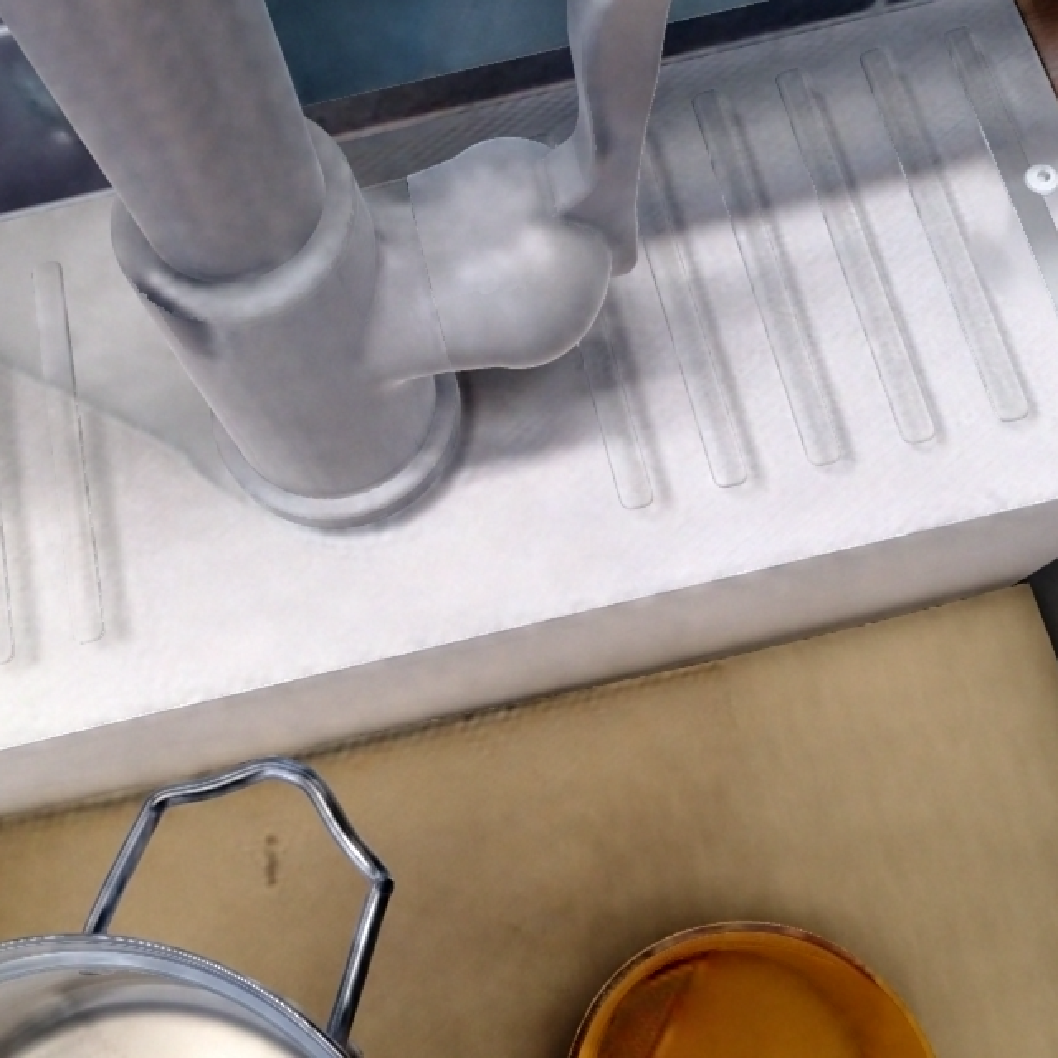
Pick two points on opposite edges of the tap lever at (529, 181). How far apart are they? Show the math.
True span ≈ 3.4 cm
Endpoints: (425, 168), (636, 195)
Apparent span = √((636 - 425)² + (195 - 168)²) = 213 px
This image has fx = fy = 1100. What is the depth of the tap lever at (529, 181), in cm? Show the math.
Distance = focal length · true span / apparent span = 1100 · 3.4 / 213 = 17.6 cm
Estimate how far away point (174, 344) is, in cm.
16.1
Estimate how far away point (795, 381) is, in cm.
21.6
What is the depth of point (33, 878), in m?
0.30
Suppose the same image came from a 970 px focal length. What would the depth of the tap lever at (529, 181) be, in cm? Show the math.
Distance = focal length · true span / apparent span = 970 · 3.4 / 213 = 15.5 cm
